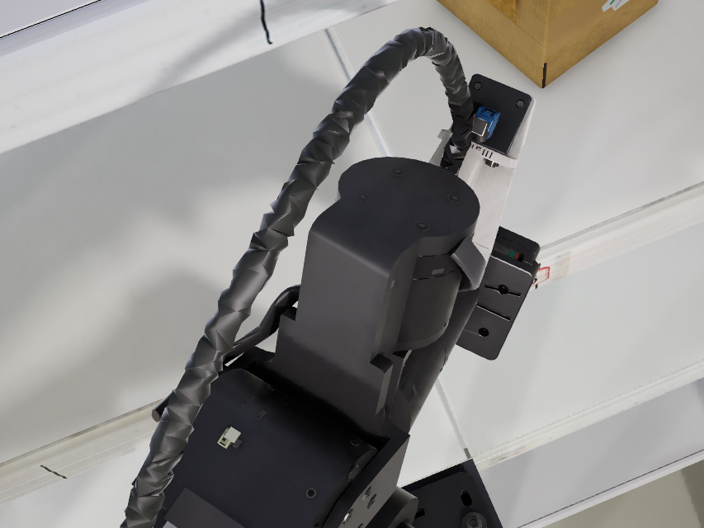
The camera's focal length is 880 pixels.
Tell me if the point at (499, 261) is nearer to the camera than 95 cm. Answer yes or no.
yes

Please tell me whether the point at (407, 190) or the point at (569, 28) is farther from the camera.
That would be the point at (569, 28).

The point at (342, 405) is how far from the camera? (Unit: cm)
Roughly 35.6 cm.

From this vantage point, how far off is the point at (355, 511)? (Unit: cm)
Roughly 33.1 cm.

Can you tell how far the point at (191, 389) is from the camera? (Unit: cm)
25.1 cm.

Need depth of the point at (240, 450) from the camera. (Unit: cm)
Roughly 32.6 cm.

